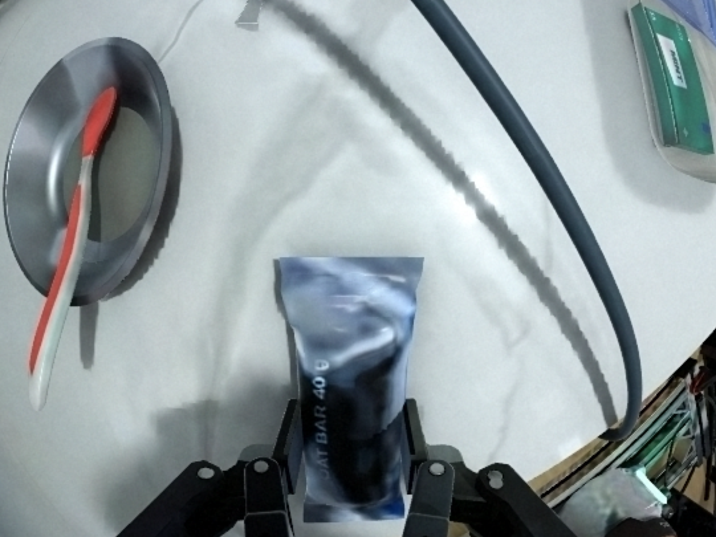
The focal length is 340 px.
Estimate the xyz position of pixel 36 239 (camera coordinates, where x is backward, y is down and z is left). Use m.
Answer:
(-0.130, -0.016, 0.179)

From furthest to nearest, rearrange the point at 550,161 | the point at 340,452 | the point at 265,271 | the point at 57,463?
the point at 57,463 > the point at 265,271 > the point at 340,452 > the point at 550,161

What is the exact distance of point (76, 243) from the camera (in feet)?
0.39

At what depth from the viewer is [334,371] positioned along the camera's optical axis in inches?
4.79

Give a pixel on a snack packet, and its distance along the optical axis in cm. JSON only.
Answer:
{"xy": [354, 302], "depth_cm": 11.7}

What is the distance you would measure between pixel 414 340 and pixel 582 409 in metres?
0.11

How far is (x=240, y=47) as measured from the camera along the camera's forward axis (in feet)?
0.44

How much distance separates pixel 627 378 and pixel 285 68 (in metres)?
0.22

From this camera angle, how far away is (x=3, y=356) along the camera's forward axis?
6.37 inches

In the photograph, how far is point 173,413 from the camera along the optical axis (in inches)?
6.25

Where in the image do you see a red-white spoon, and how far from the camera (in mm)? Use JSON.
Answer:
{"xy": [43, 359], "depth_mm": 94}

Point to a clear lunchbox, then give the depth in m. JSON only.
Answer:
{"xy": [702, 122], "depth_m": 0.086}

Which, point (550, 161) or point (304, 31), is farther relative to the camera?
point (304, 31)

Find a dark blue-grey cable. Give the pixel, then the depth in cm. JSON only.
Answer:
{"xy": [569, 208], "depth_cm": 9.7}

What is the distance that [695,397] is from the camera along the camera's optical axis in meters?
0.31

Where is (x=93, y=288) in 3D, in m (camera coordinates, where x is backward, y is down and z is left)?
(-0.121, 0.009, 0.119)

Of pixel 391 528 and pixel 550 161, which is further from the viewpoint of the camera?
pixel 391 528

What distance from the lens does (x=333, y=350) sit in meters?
0.12

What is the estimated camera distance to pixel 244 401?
156 millimetres

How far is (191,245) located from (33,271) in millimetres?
96

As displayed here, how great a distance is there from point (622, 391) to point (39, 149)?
0.37 metres
